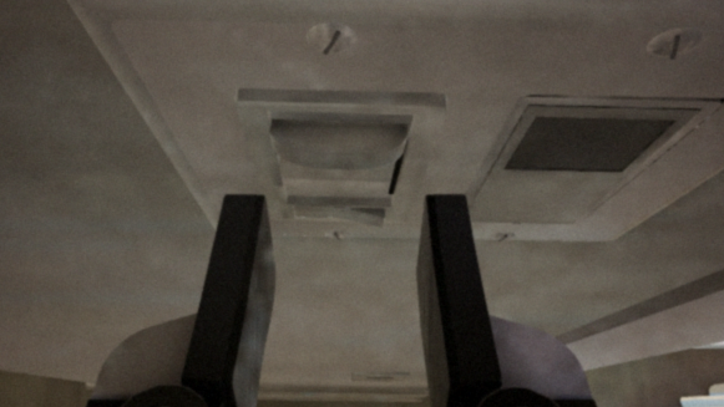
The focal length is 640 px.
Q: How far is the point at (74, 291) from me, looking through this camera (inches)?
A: Around 11.4 in
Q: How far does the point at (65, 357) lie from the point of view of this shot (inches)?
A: Around 24.0 in
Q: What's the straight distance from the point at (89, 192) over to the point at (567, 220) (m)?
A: Around 0.121 m
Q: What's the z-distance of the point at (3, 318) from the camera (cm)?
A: Around 36.8 cm
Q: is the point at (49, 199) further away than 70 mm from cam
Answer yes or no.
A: Yes
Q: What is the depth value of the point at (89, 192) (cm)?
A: Around 16.2 cm
